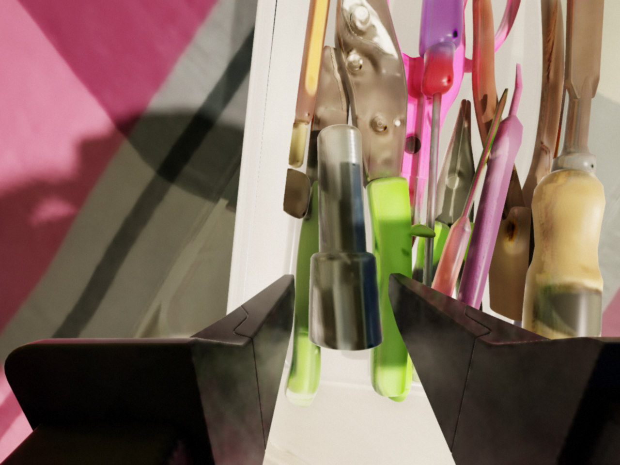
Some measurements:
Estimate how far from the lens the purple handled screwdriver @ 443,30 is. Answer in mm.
around 118 mm
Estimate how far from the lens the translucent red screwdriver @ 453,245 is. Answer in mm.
around 121 mm
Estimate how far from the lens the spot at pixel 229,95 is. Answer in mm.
around 150 mm
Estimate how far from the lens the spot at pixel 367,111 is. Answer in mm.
around 125 mm
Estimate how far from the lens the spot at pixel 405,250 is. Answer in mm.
around 118 mm
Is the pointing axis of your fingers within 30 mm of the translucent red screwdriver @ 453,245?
no
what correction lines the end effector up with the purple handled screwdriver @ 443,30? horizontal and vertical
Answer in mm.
right 48 mm; up 109 mm
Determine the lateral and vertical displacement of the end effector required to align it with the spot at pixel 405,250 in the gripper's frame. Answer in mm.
right 30 mm; up 11 mm
